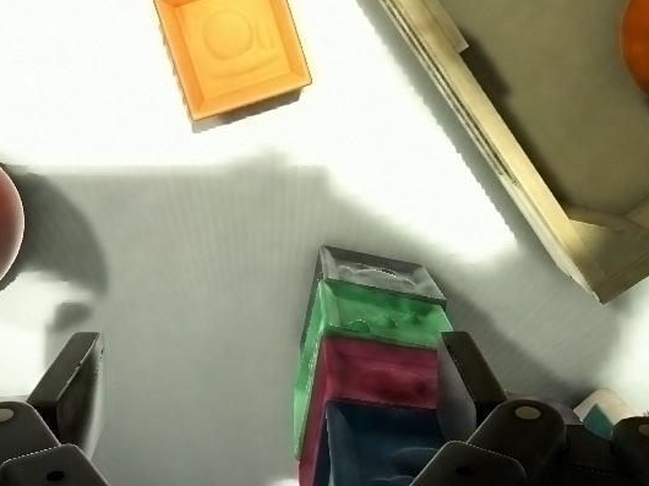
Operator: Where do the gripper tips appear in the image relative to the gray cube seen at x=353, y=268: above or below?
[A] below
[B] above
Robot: A
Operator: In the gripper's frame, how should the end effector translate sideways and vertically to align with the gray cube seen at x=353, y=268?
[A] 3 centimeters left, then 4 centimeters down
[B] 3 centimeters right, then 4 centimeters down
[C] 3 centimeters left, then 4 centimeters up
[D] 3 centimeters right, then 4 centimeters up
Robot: B
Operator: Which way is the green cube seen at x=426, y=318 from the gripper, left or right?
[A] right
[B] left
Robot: A
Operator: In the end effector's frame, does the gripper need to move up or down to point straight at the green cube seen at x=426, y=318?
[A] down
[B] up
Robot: A
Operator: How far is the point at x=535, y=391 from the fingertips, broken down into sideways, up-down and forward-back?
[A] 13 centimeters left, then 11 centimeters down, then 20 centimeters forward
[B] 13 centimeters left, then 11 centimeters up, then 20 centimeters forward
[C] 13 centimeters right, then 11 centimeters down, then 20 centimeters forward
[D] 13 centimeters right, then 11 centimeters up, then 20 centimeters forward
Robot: C
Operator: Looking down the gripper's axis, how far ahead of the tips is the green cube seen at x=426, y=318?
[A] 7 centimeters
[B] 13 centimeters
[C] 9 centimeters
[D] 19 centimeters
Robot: B
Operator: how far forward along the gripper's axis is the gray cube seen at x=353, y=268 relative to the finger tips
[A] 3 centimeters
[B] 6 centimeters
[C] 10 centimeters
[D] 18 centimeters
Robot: D
